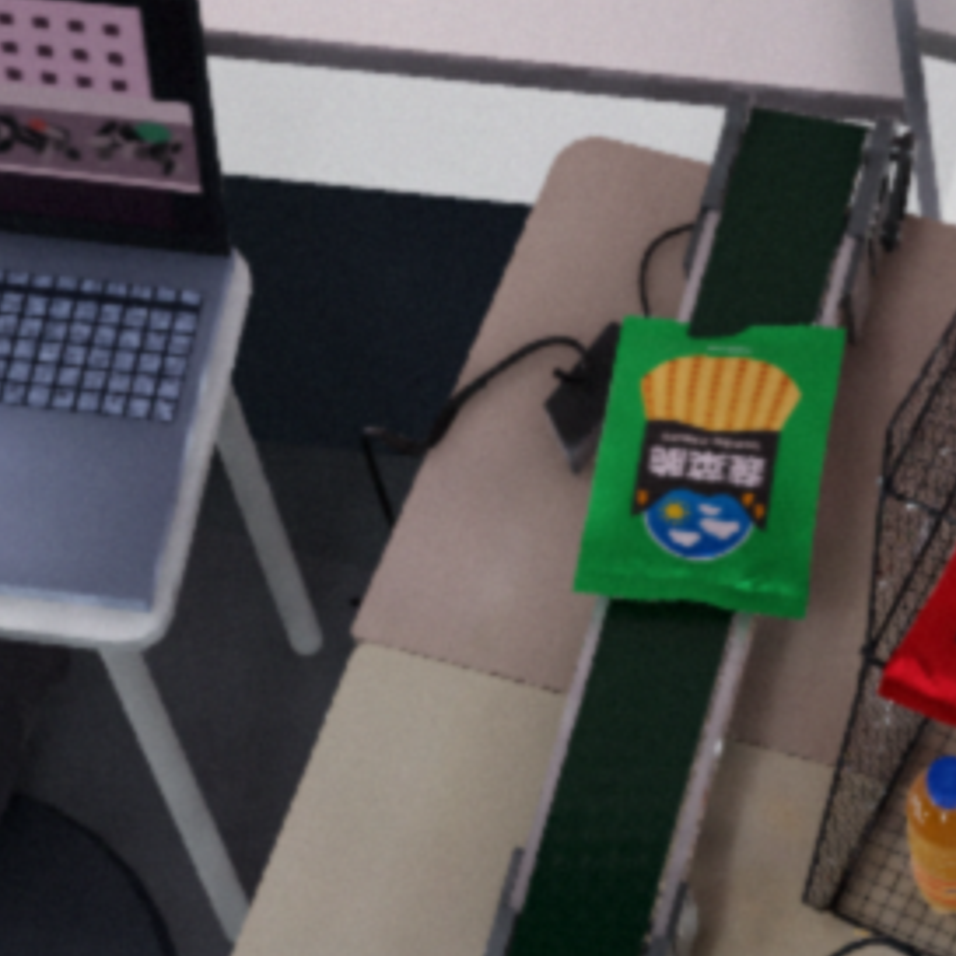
Question: Any idea how wide the green chip bag near column 747, row 488 is?
[A] 0.15 m [B] 0.09 m
Answer: [A] 0.15 m

Question: How much is the distance from the green conveyor near column 635, row 772 to the green chip bag near column 747, row 488?
[A] 0.20 m [B] 0.32 m
Answer: [A] 0.20 m

